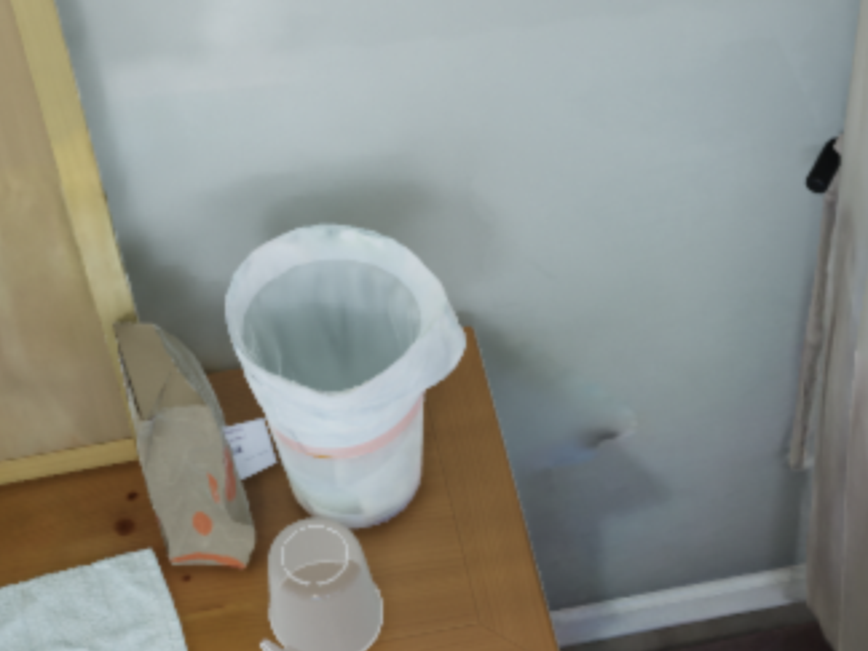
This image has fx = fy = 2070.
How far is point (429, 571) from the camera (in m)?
2.358
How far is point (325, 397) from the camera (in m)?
2.155
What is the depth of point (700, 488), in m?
2.987
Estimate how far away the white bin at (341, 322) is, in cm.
249.3
